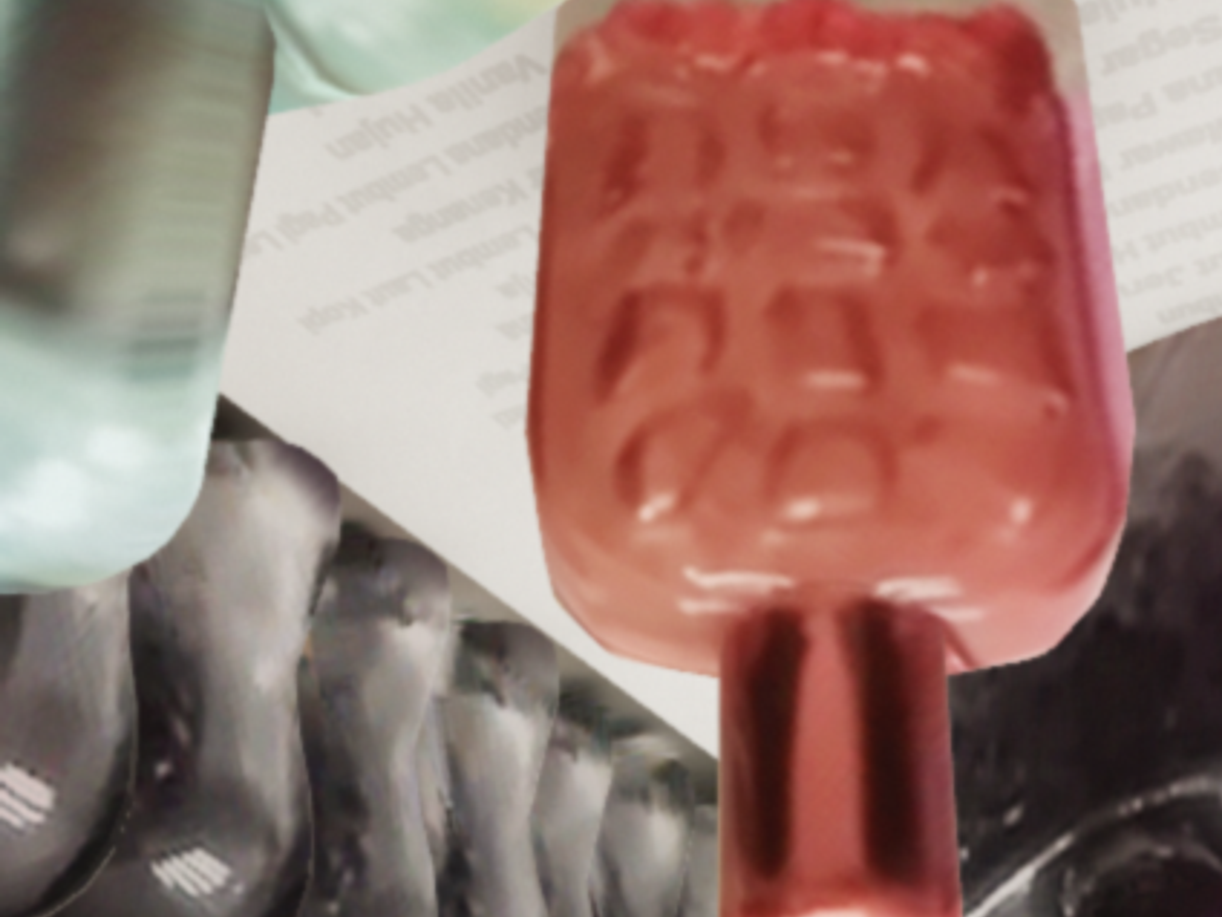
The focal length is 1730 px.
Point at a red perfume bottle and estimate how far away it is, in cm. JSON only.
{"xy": [831, 514], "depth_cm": 15.9}
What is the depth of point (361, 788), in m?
0.275
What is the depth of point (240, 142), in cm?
9.4
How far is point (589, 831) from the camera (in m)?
0.348
